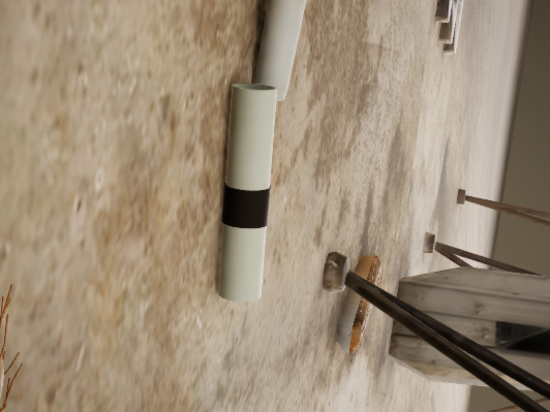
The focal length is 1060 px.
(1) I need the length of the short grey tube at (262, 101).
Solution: It comes to about 89 millimetres.
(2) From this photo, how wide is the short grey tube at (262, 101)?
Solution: It's about 19 millimetres across.
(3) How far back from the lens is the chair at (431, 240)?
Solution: Maybe 1283 millimetres.
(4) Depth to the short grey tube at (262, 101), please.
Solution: Estimated at 409 millimetres.
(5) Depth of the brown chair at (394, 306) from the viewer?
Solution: Estimated at 654 millimetres.
